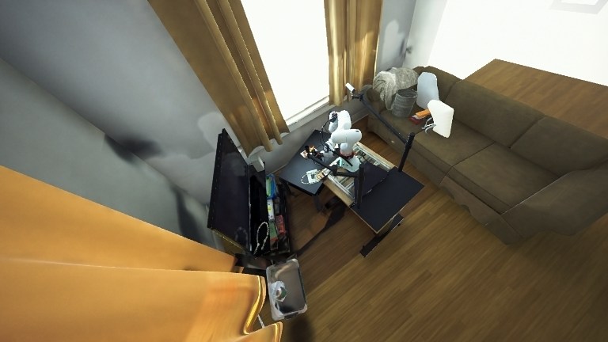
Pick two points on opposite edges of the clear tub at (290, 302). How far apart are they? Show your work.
Physical size ≈ 37.7 cm
Edge pixels: (268, 292), (303, 287)
Size in the image = √((303 - 268)² + (292 - 287)²) = 35 px
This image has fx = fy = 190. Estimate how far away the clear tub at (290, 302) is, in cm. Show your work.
Distance from the camera = focal length · physical size / size in the image = 190 · 37.7 / 35 = 204.7 cm
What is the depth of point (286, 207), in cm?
258.0
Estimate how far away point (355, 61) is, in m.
2.233
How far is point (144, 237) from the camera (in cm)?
98.7
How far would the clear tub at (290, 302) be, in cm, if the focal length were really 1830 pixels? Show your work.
Distance from the camera = focal length · physical size / size in the image = 1830 · 37.7 / 35 = 1971.2 cm
